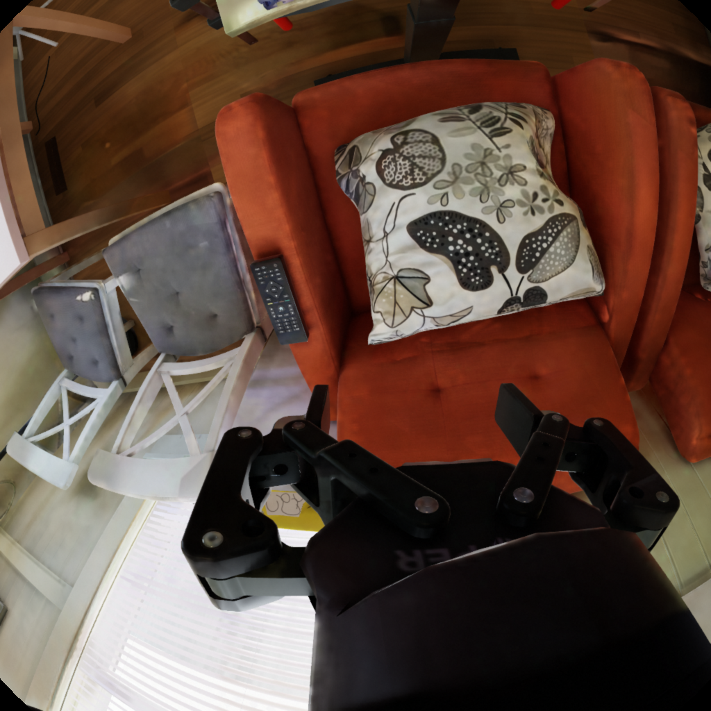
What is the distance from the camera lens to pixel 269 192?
449mm

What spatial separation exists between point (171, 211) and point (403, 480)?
816mm

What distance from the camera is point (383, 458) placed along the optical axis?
21.24 inches

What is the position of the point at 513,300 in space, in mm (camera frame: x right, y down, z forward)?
(261, -90, 499)

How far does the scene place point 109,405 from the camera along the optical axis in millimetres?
945

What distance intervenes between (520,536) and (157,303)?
37.24 inches

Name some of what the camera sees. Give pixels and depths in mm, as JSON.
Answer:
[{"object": "gray seat cushion", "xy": [179, 268], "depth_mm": 726}, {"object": "white chair", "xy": [35, 457], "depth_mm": 737}, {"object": "remote control", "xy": [275, 273], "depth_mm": 502}]

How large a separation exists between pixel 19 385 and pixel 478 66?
2.04 meters

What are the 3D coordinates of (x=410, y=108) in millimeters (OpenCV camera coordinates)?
(106, -473, 506)

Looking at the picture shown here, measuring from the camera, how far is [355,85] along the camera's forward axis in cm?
49.3

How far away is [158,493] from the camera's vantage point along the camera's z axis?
1.784 ft

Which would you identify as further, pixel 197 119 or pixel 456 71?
pixel 197 119

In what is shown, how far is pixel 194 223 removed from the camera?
0.66 meters

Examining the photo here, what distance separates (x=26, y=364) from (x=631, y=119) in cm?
220.0

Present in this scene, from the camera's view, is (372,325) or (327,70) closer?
(372,325)

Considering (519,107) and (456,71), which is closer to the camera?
(519,107)

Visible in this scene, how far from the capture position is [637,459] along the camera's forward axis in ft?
0.27

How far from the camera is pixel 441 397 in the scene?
0.57m
